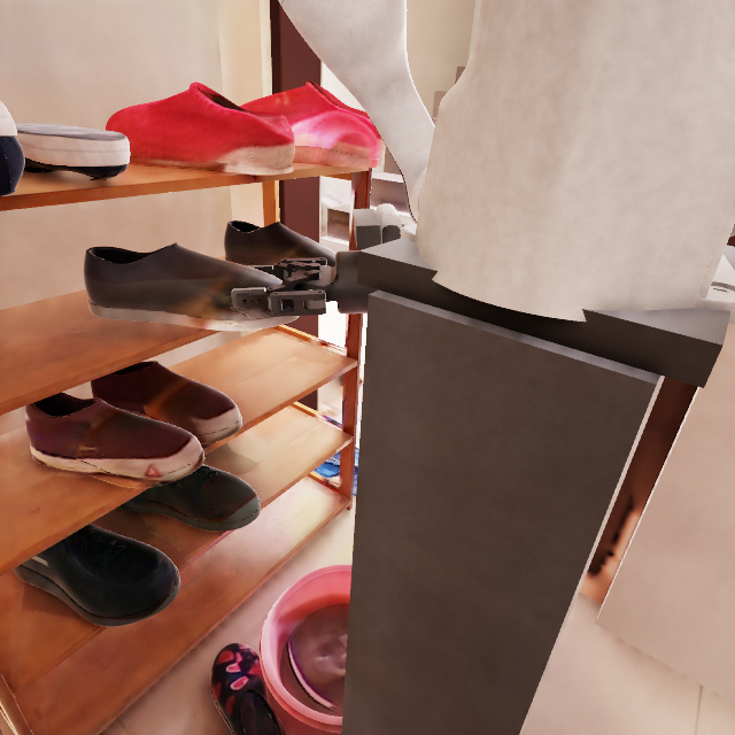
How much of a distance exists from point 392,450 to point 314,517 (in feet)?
2.83

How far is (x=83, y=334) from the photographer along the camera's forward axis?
60.6cm

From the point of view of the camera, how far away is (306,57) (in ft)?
3.28

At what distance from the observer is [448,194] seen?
0.789 feet

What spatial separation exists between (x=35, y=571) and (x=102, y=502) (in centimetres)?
19.7

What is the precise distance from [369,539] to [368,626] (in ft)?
0.30

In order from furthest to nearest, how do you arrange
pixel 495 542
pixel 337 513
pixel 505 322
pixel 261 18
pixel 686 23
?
1. pixel 337 513
2. pixel 261 18
3. pixel 495 542
4. pixel 505 322
5. pixel 686 23

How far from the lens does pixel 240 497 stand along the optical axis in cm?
80.9

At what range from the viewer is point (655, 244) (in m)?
0.20

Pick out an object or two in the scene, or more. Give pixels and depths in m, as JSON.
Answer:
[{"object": "maroon sneaker", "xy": [85, 434], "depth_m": 0.624}, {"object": "red slipper", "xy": [188, 140], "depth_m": 0.600}, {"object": "black loafer", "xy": [160, 287], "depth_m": 0.554}, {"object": "upturned shoe", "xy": [46, 141], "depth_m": 0.458}]

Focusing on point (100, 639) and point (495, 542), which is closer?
point (495, 542)

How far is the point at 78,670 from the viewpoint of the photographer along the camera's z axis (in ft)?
2.57

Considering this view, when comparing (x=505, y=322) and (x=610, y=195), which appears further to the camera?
(x=505, y=322)

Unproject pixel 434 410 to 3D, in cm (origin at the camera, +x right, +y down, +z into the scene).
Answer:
(3.6, 2.3, 26.2)

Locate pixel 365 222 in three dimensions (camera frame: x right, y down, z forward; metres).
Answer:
(-0.002, -0.157, 0.531)

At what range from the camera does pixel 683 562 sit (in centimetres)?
79.6

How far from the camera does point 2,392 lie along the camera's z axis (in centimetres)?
48.5

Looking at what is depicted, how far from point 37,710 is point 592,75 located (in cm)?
100.7
